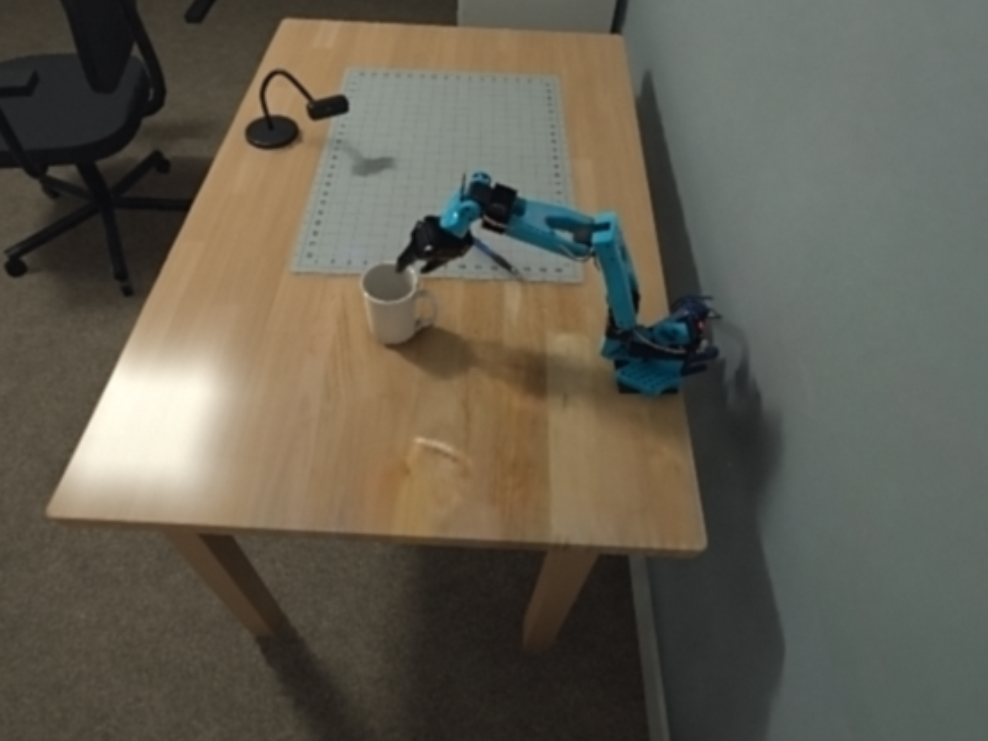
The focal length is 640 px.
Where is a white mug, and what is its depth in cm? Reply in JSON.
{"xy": [398, 308], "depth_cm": 84.8}
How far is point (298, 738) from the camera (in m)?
1.231
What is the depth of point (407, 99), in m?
1.307
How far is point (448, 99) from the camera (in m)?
1.312
